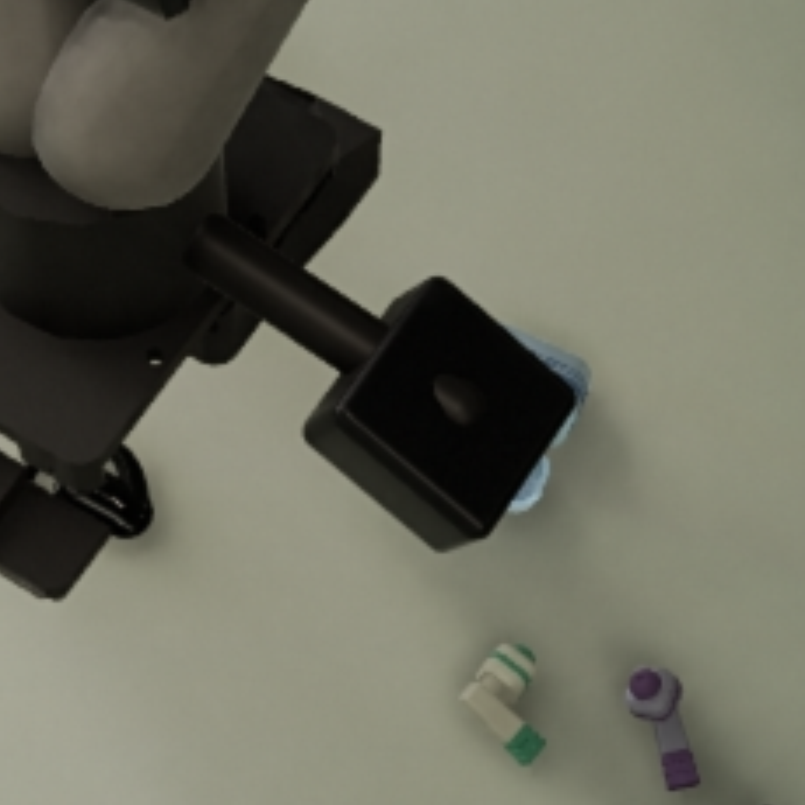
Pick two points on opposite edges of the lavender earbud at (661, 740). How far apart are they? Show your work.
Physical span ≈ 3.5 cm
Edges: (648, 669), (671, 790)
Span in pixels = √((671 − 648)² + (790 − 669)²) = 123 px
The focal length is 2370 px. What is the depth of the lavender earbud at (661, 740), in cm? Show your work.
Distance = focal length × physical span ÷ span in pixels = 2370 × 3.5 ÷ 123 = 67.4 cm
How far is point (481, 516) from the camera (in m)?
0.480
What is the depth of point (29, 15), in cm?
45.6
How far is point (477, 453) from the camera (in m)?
0.483
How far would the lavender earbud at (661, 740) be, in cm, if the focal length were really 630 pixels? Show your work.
Distance = focal length × physical span ÷ span in pixels = 630 × 3.5 ÷ 123 = 17.9 cm
